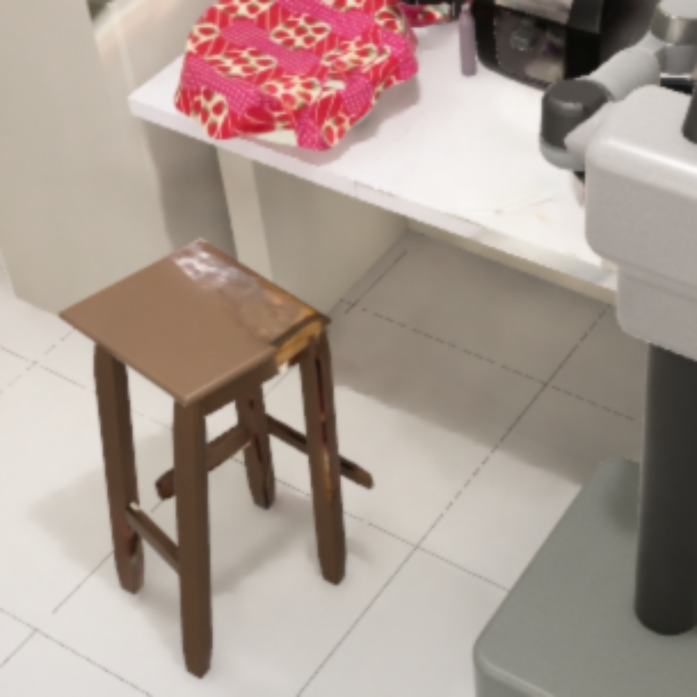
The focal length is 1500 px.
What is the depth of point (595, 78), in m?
2.260
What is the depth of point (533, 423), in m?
3.534
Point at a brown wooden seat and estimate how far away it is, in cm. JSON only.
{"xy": [229, 325], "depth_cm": 272.5}
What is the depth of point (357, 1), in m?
3.012
